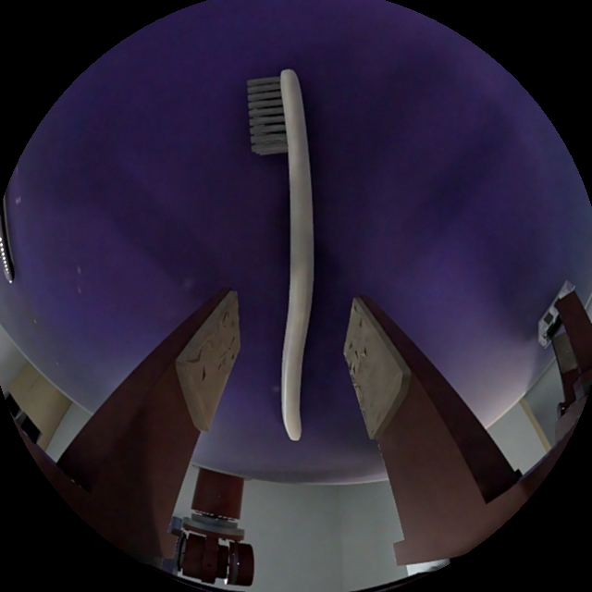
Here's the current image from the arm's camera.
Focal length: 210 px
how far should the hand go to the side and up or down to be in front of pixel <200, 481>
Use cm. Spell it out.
Nineteen centimetres to the left / forty centimetres down

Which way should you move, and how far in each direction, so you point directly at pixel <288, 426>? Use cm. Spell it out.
Zero centimetres to the left / eight centimetres down

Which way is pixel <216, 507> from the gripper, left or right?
Left

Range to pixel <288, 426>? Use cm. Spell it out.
Eleven centimetres

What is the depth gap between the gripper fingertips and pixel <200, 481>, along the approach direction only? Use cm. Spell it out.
Six centimetres

